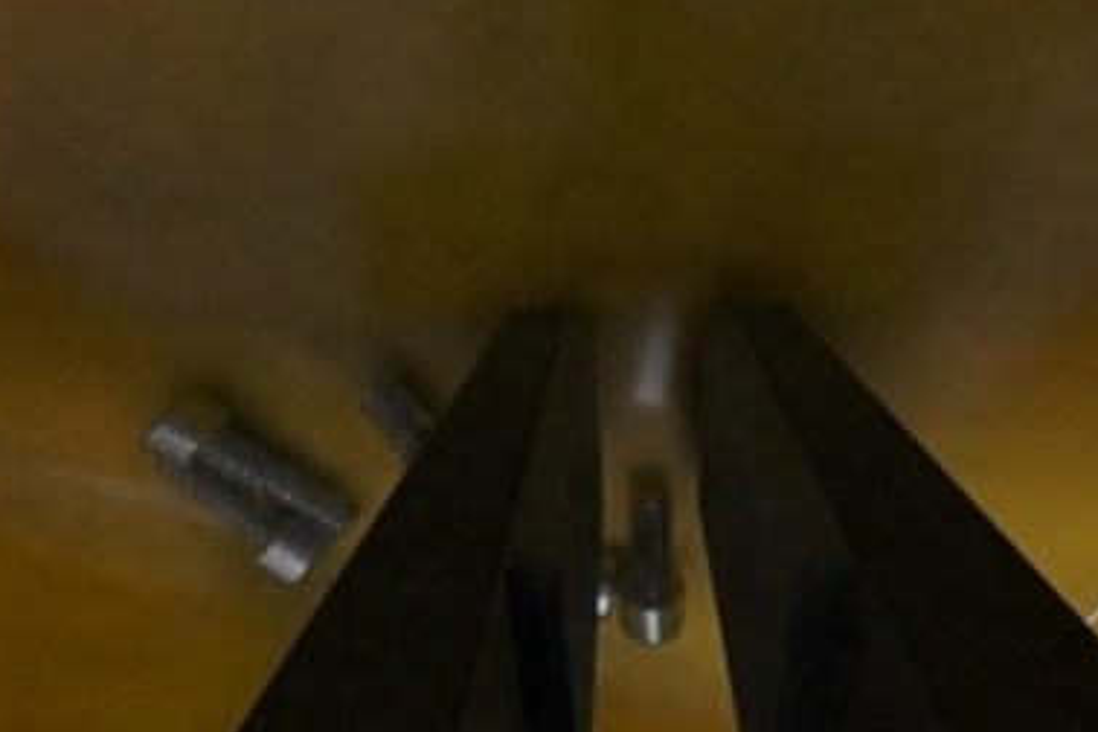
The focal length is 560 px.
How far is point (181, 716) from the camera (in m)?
0.066
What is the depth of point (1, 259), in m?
0.065
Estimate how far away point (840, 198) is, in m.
0.061
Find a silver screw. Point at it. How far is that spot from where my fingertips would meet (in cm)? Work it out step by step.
Where the fingertips would meet: at (652, 423), depth ≈ 6.7 cm
Silver screw: at (660, 620), depth ≈ 7.3 cm
Forward = object depth − fingertip depth = 7.3 − 6.7 = 0.6 cm
Right of the fingertips ≈ 0.2 cm
Down from the fingertips ≈ 2.7 cm
Distance = √(forward² + right² + down²) = √(0.6² + 0.2² + 2.7²) = 2.8 cm
